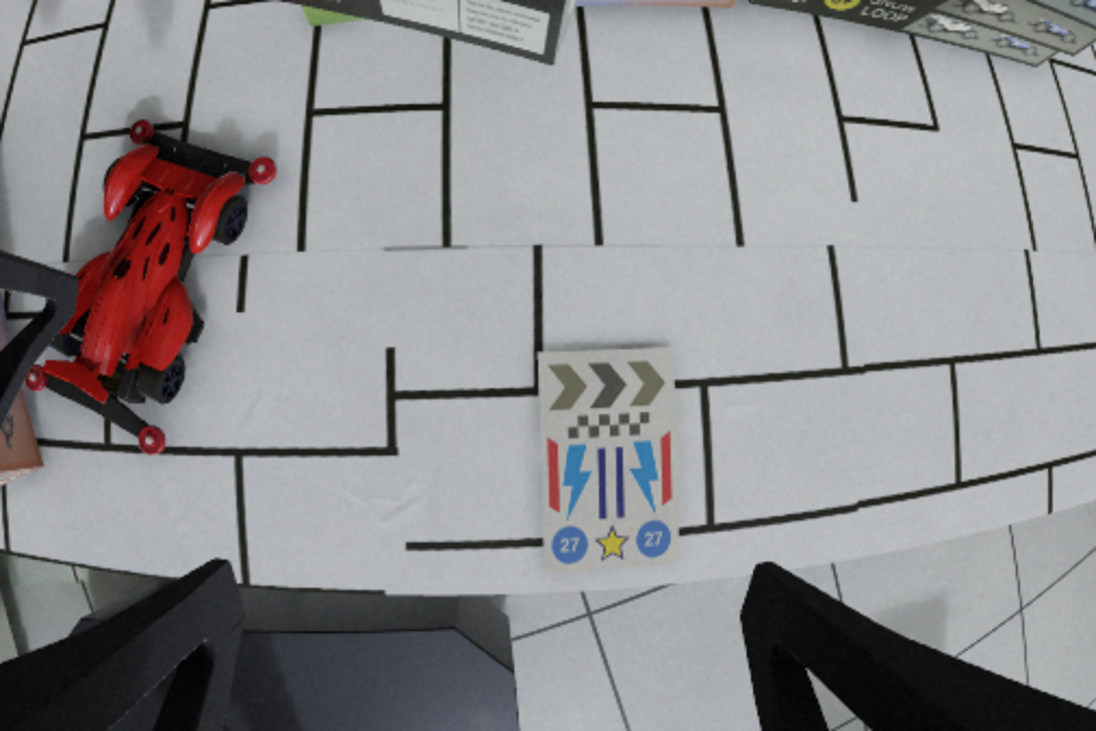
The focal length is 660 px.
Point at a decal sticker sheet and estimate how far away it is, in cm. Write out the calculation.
Pixel: (597, 484)
Opposite edges: (605, 349), (612, 567)
Apparent size = √((612 - 605)² + (567 - 349)²) = 218 px
Real size ≈ 9.8 cm
Depth = focal length · real size / apparent size = 660 · 9.8 / 218 = 29.7 cm
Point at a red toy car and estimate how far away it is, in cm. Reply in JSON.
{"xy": [137, 304], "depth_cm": 26.9}
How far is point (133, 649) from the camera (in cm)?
6.9
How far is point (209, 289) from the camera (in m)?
0.295
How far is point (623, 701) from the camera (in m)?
0.885
